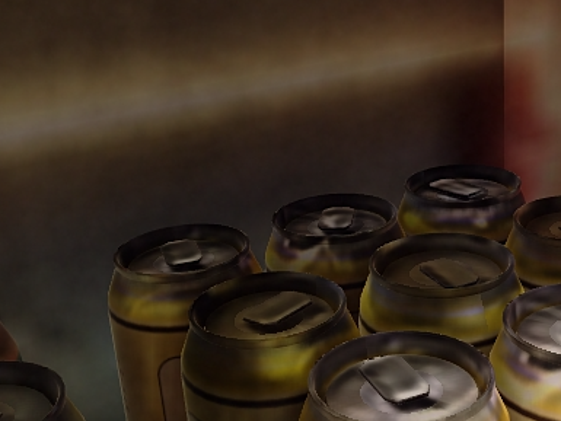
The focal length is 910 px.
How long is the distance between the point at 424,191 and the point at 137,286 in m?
0.15

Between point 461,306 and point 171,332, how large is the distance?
0.11m

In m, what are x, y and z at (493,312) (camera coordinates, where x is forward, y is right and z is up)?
(0.322, 0.076, -0.037)

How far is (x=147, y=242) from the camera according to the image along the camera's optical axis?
39.8 centimetres

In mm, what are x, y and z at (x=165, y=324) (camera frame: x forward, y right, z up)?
(355, -44, -44)

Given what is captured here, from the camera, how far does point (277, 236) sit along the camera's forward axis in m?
0.39

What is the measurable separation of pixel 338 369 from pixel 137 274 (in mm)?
104

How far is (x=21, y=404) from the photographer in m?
0.28

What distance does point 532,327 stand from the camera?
11.75 inches

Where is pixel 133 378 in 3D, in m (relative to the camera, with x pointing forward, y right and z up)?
(0.371, -0.059, -0.067)

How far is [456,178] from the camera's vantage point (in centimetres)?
45.1

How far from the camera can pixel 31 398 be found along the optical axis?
11.32 inches

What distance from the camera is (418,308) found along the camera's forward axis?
1.057ft

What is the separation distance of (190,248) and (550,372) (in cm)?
16.9

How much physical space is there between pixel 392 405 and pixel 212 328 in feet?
0.27

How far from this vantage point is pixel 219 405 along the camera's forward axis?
30.4 cm

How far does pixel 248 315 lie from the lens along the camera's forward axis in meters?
0.32

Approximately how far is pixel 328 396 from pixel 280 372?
3.0cm
